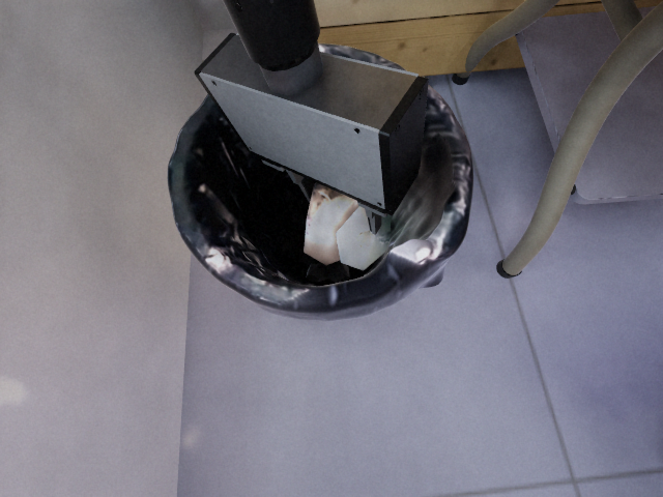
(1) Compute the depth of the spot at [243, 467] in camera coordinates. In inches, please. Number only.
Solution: 15.5
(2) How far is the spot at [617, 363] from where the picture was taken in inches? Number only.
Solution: 16.1
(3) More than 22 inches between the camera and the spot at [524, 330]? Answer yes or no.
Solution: No
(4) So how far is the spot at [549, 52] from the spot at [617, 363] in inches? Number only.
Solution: 17.4
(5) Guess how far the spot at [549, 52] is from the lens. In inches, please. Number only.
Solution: 15.7
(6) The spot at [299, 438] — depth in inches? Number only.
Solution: 15.8
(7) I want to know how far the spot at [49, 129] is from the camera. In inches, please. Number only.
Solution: 10.2
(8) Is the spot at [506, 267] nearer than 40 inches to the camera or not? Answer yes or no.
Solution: Yes
